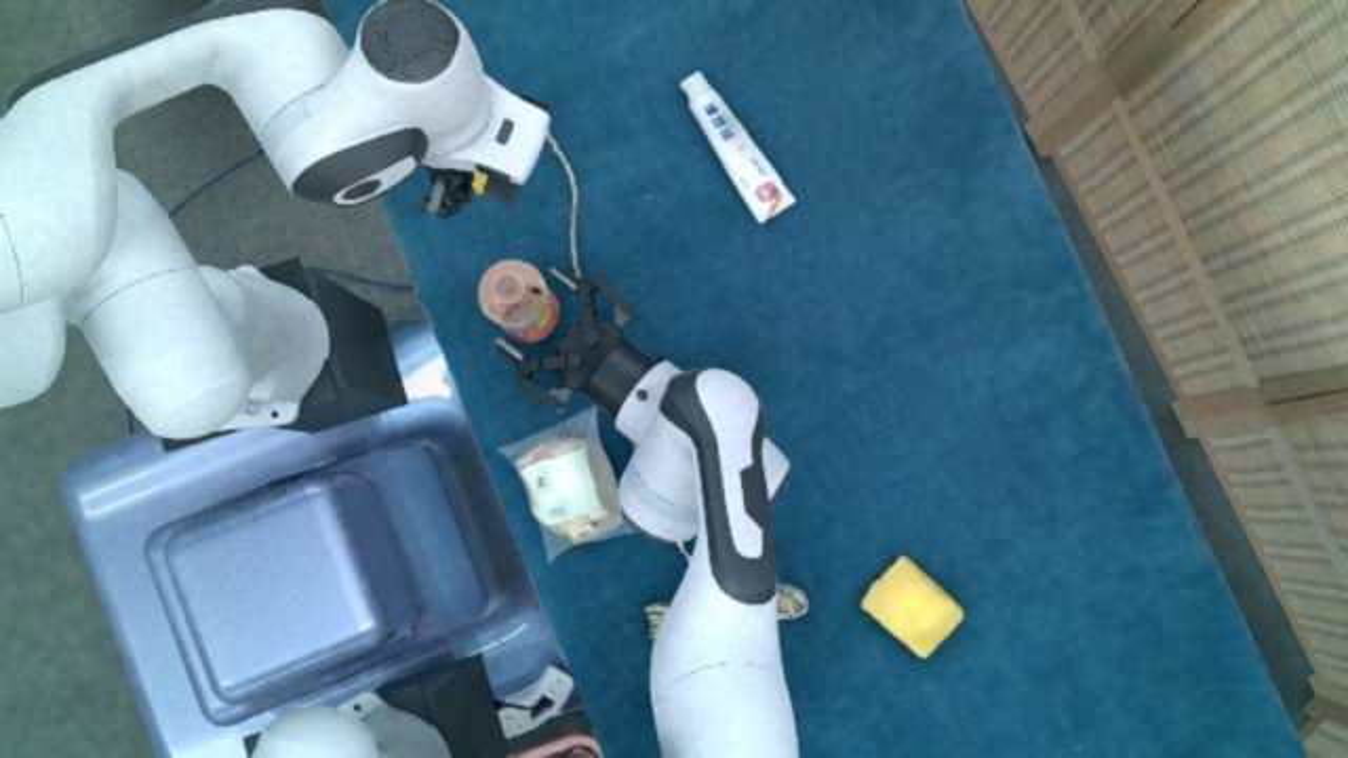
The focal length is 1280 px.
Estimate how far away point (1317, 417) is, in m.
1.689
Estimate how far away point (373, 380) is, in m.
1.612
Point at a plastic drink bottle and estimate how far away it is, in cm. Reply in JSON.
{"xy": [512, 297], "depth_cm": 125.0}
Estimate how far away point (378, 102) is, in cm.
92.8
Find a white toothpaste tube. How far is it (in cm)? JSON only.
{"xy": [727, 137], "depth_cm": 144.3}
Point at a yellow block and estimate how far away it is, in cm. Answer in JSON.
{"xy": [896, 603], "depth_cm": 139.5}
